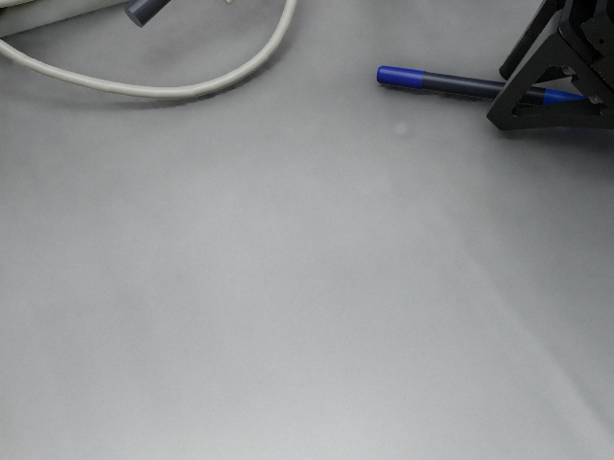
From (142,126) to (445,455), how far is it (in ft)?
0.903

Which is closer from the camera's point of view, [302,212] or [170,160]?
[302,212]

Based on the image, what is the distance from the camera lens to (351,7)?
563mm

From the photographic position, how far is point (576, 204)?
16.72 inches

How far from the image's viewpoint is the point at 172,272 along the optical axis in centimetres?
42.5

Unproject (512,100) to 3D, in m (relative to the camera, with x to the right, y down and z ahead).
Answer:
(0.108, -0.068, 0.437)

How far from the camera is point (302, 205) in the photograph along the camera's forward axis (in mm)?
446

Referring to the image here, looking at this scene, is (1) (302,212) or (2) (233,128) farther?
(2) (233,128)

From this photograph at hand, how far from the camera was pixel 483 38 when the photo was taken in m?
0.524

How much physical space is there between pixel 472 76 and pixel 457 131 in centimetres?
5.0

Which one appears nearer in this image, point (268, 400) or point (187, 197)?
point (268, 400)

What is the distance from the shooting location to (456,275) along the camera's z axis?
403 millimetres

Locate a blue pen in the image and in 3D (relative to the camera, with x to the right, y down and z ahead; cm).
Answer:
(491,88), at (10.5, -8.1, 47.6)

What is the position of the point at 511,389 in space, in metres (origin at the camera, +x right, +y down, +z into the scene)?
(0.088, 0.069, 0.359)

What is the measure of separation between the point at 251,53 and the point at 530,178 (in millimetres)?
204

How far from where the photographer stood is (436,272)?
40.6cm

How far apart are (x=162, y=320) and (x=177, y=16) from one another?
0.262m

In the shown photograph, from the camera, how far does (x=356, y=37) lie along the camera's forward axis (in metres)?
0.540
